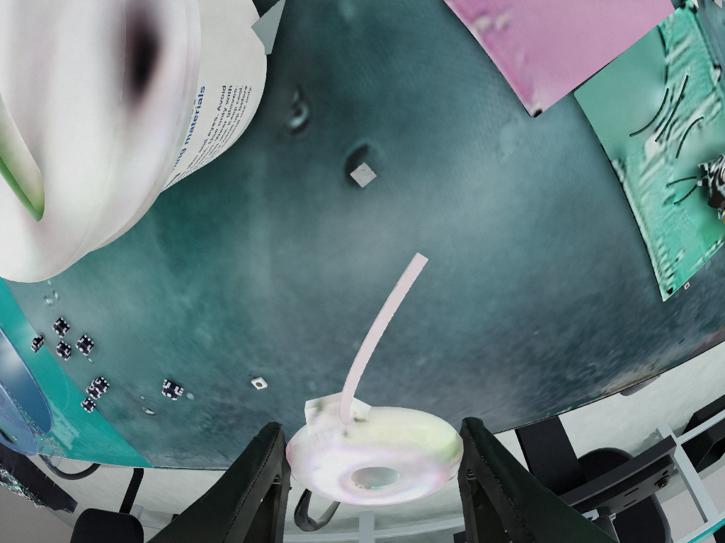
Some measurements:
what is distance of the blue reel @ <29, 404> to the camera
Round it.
18 centimetres
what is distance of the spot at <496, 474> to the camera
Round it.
6 centimetres
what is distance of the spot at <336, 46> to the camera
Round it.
9 centimetres
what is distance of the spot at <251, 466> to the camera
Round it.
7 centimetres
